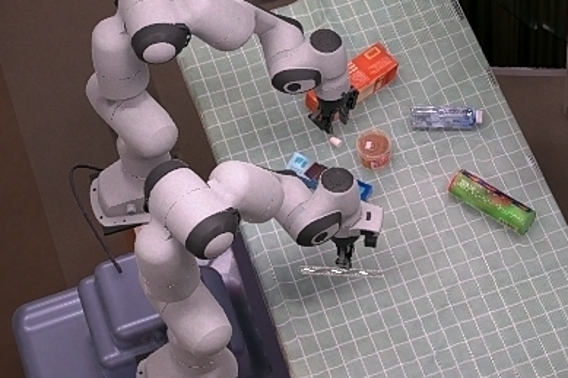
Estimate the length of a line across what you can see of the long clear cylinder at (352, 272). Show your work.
Actual span: about 19.3 cm
Opposite edges: (299, 269), (383, 274)
Span in pixels = sqrt((383 - 299)^2 + (274 - 269)^2) = 84 px
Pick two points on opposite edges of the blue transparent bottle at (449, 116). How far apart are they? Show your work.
Actual span: about 16.0 cm
Opposite edges: (408, 116), (475, 116)
Span in pixels = 475 - 408 = 67 px
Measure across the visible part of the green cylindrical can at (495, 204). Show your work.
Actual span: about 21.0 cm
Opposite edges: (452, 179), (531, 225)
Span in pixels = sqrt((531 - 452)^2 + (225 - 179)^2) = 91 px
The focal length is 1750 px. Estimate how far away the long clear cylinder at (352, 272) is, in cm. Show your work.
Distance from the camera = focal length * actual span / span in pixels = 1750 * 19.3 / 84 = 402.1 cm
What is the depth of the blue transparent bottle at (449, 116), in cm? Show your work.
Distance from the camera = focal length * actual span / span in pixels = 1750 * 16.0 / 67 = 417.9 cm
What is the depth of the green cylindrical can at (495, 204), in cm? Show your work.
Distance from the camera = focal length * actual span / span in pixels = 1750 * 21.0 / 91 = 403.8 cm
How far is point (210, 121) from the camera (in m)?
4.248
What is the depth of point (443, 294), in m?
3.973
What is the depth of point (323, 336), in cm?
392.6
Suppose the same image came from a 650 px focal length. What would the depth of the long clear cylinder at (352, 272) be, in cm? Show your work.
Distance from the camera = focal length * actual span / span in pixels = 650 * 19.3 / 84 = 149.3 cm
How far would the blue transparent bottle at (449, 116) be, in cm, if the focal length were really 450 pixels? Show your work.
Distance from the camera = focal length * actual span / span in pixels = 450 * 16.0 / 67 = 107.5 cm
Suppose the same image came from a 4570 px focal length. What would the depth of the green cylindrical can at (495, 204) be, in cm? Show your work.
Distance from the camera = focal length * actual span / span in pixels = 4570 * 21.0 / 91 = 1054.6 cm
